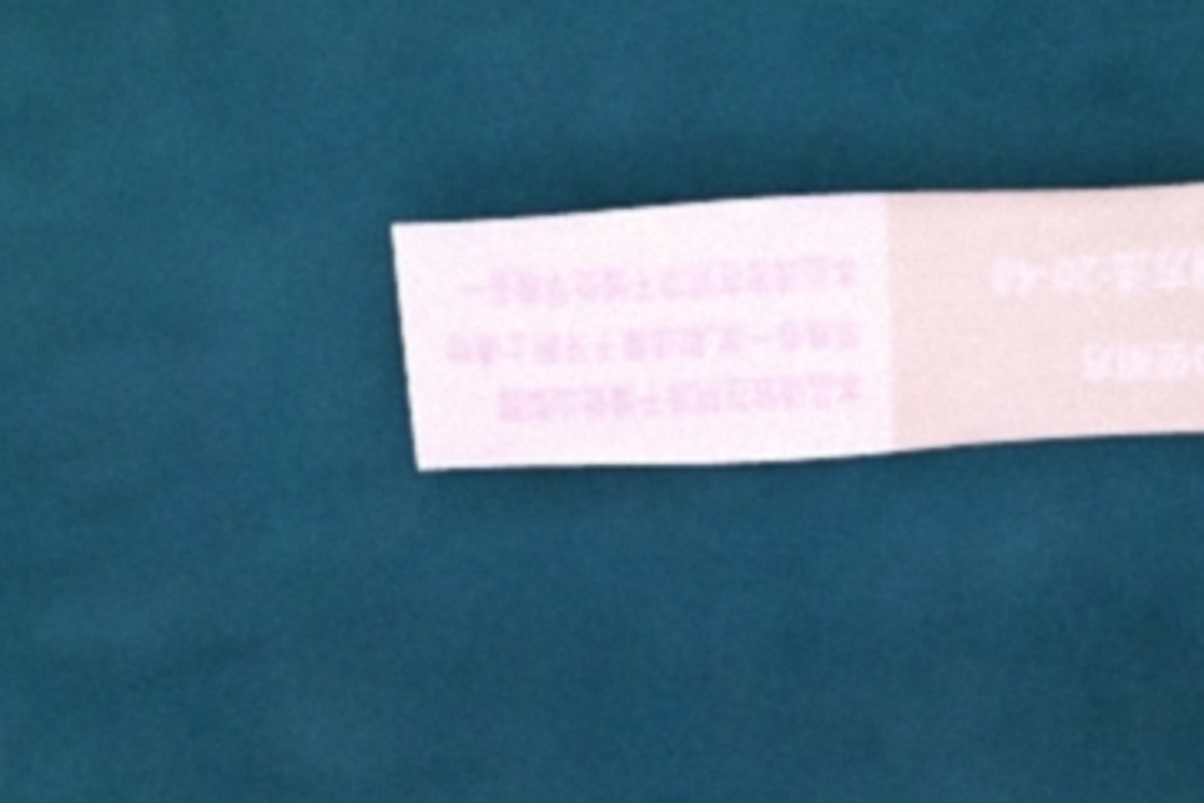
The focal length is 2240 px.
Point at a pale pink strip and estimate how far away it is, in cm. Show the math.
Location: (532, 296)
Endpoints: (951, 193), (964, 444)
Apparent size = sqrt((964 - 951)**2 + (444 - 193)**2) = 251 px
True size ~ 1.7 cm
Depth = focal length * true size / apparent size = 2240 * 1.7 / 251 = 15.2 cm
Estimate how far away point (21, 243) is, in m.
0.157
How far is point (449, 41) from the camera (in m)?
0.152
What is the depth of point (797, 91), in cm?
15.3
